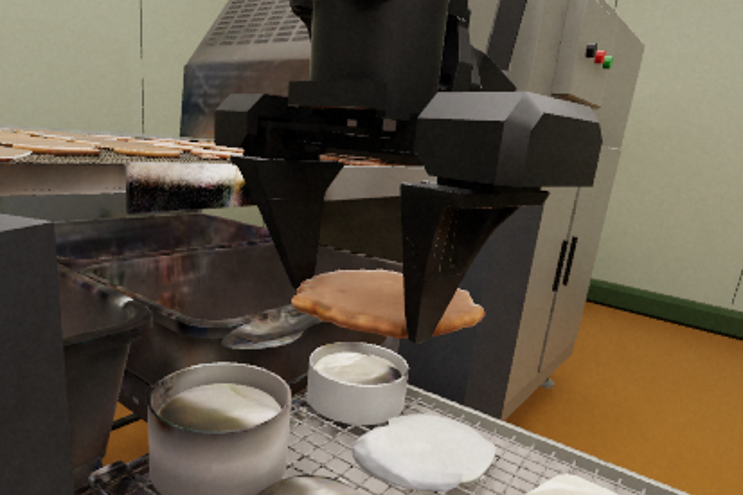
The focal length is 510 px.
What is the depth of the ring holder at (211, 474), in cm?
46.9
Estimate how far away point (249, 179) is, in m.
0.261
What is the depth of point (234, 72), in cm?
115.3
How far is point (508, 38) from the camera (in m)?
0.714
